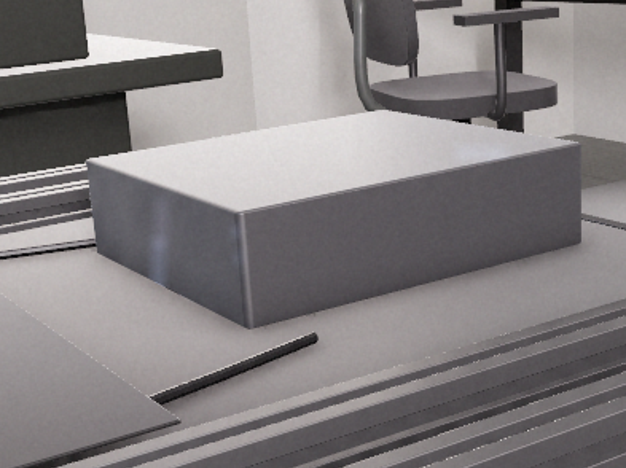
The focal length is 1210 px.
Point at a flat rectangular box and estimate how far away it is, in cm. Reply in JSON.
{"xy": [427, 206], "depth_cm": 73.5}
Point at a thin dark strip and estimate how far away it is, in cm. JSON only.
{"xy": [231, 371], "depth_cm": 61.3}
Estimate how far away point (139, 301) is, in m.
0.754
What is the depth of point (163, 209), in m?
0.752
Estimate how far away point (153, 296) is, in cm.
76.2
